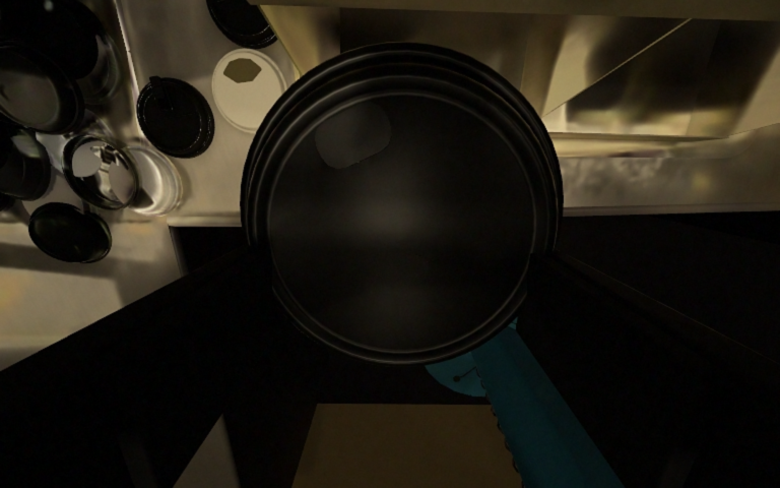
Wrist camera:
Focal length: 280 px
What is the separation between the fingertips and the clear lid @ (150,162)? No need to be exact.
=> 42 cm
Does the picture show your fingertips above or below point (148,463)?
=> above
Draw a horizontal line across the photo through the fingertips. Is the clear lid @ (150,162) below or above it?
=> above
